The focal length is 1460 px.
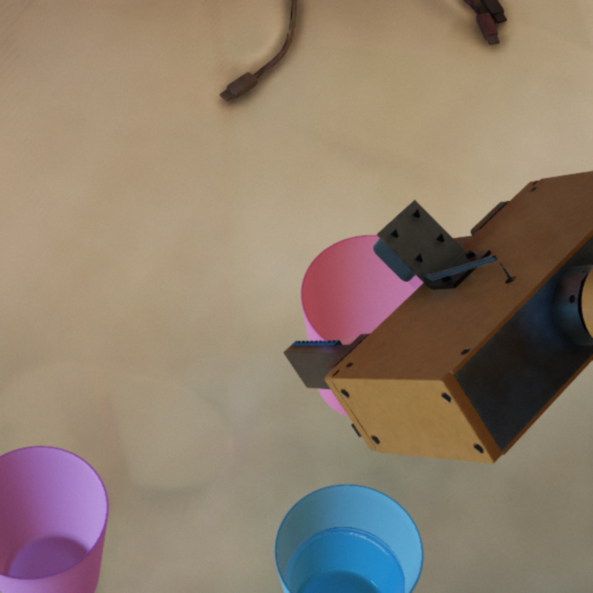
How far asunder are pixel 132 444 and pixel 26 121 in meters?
0.267

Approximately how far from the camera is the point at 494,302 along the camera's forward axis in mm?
621

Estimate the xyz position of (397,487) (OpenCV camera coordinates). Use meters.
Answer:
(0.060, 0.113, 0.861)

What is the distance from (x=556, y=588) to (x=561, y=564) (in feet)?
0.051

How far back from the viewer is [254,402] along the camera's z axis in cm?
89.1

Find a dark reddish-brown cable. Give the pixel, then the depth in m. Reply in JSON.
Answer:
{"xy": [484, 22], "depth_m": 1.070}

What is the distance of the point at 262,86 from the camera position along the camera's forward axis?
103.7 centimetres

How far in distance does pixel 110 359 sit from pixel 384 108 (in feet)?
0.901

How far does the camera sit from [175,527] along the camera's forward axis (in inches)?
33.18

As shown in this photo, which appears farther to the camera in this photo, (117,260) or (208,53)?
(208,53)

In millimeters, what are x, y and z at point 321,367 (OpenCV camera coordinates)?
(12, 35, 724)

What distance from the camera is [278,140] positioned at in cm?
101.0

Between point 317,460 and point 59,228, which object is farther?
point 59,228

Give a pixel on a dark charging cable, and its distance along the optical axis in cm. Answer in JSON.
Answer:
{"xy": [232, 90], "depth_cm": 102.6}

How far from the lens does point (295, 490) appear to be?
85.8cm

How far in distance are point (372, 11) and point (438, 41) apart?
56 millimetres

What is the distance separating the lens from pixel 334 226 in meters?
0.969

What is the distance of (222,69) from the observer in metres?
1.045

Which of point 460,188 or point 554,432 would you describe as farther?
point 460,188
